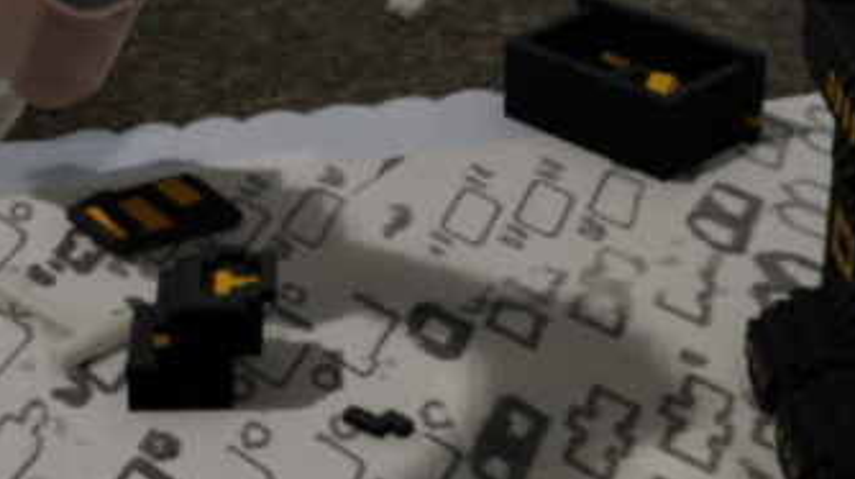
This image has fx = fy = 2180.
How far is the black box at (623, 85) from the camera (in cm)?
113.0
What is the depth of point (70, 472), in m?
0.895
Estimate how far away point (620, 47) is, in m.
1.182
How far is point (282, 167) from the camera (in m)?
1.130
